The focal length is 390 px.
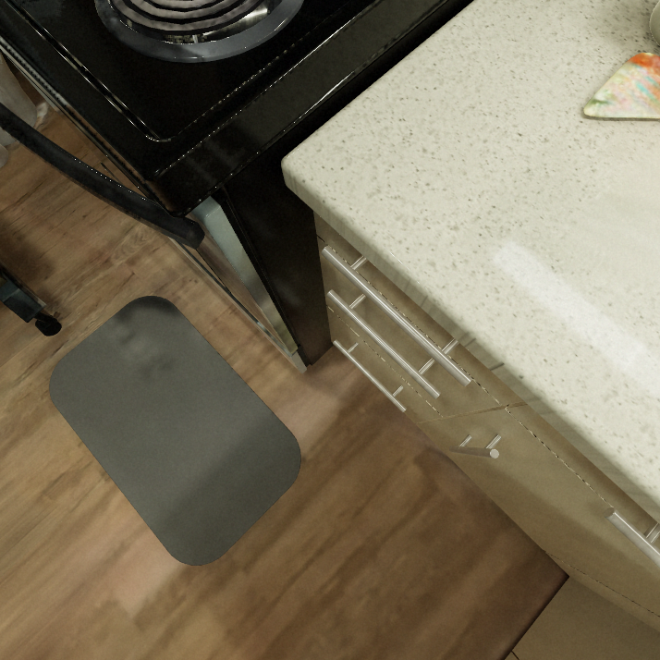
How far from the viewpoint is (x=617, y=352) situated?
0.287m

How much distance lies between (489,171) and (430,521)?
3.216ft

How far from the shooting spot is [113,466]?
1.108 metres

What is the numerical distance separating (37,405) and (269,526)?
77.9 centimetres

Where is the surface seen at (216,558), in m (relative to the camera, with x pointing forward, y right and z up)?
(1.034, -0.301, -0.612)

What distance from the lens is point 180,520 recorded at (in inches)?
41.81

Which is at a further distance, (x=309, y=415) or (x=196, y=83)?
(x=309, y=415)

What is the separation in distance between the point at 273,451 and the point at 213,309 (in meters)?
0.477

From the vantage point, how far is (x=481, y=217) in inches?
12.64

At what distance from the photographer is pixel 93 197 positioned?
4.458 ft

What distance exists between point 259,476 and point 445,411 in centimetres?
63.7

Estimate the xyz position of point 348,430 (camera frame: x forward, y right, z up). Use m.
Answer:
(1.118, 0.057, -0.291)

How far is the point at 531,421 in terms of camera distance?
0.410 metres

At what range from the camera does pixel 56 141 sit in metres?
1.426

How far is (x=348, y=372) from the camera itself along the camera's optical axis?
116.3 centimetres

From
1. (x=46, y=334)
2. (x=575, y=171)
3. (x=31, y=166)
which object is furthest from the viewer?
(x=31, y=166)

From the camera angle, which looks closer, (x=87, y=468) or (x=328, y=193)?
(x=328, y=193)
